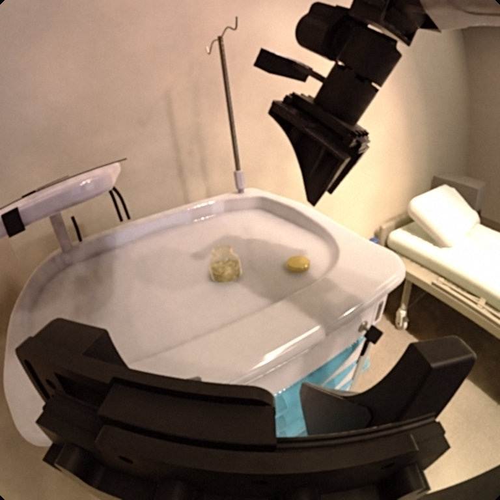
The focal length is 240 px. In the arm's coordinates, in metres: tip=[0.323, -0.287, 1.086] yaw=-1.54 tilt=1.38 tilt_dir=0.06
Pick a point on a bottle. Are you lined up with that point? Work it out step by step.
Bottle: pixel (224, 265)
Where the gripper would land if lowered vertically: (280, 491)
Offset right in the image ≈ -0.050 m
Offset up in the image ≈ 0.207 m
Image right, in the arm's axes = (cos(yaw), sin(yaw)) = (cos(-1.54), sin(-1.54)) = (0.031, -1.000)
Image up, in the arm's axes = (-sin(yaw), cos(yaw)) = (1.000, 0.031)
Move = offset right · image right + offset up · image up = -0.050 · (0.031, -1.000) + 0.207 · (1.000, 0.031) = (0.205, 0.056) m
Target = tip + move = (0.323, -0.287) + (0.205, 0.056) = (0.528, -0.231) m
Length of the move = √(0.205² + 0.056²) = 0.213 m
Lined up (within 0.02 m)? 0.213 ≥ 0.02, so no
